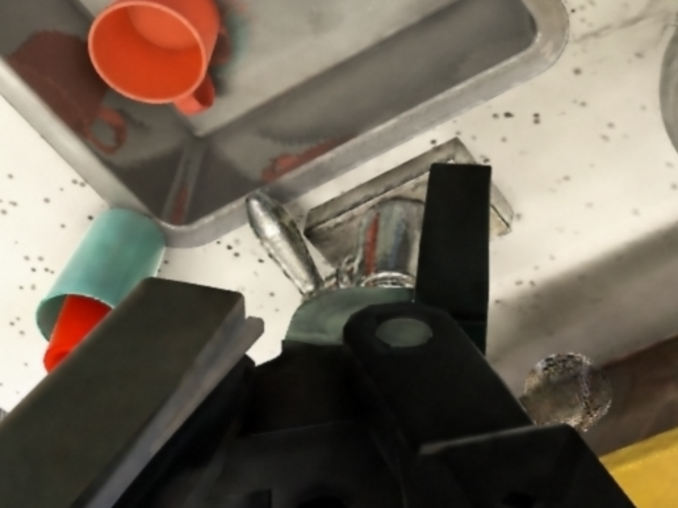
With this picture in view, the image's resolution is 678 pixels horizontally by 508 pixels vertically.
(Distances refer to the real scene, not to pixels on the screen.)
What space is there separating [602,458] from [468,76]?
247mm

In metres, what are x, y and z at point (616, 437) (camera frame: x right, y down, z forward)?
(0.137, 0.091, 0.728)

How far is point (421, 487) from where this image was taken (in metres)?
0.110

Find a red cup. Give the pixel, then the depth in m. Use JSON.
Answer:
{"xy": [151, 57], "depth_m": 0.755}

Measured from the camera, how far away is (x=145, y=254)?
73.2 cm

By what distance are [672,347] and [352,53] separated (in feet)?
0.727

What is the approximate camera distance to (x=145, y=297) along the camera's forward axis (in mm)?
123

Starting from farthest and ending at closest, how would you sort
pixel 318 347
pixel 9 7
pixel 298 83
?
pixel 298 83 → pixel 9 7 → pixel 318 347

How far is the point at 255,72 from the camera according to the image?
2.511 ft

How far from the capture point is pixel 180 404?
11.3cm

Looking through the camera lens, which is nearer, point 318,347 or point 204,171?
point 318,347

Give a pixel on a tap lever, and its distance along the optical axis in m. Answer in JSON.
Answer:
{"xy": [276, 221], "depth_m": 0.701}

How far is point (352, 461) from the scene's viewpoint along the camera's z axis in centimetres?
12.6

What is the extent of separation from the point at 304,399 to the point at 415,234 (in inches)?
21.80

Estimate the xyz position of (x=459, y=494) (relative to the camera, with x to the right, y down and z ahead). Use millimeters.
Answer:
(8, 16, 100)

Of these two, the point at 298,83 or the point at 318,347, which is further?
the point at 298,83

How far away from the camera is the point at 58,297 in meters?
0.733

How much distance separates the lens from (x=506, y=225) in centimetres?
70.0

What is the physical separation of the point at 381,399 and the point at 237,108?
672 millimetres
